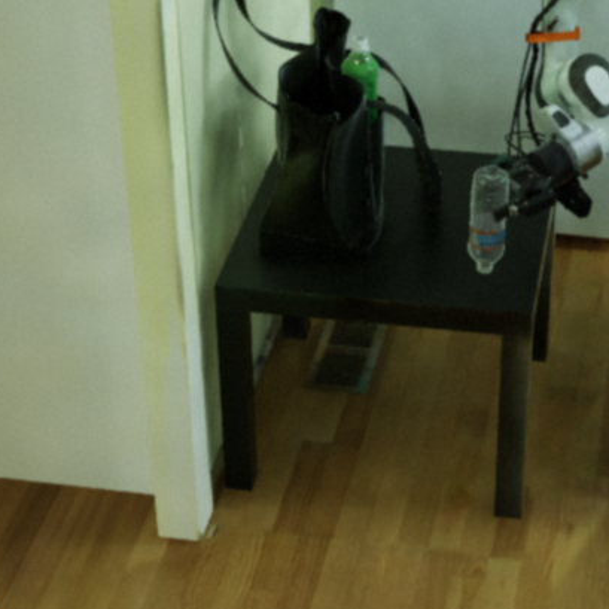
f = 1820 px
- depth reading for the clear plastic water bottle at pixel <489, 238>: 10.0 feet
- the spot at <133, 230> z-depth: 9.5 feet
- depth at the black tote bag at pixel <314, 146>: 10.0 feet
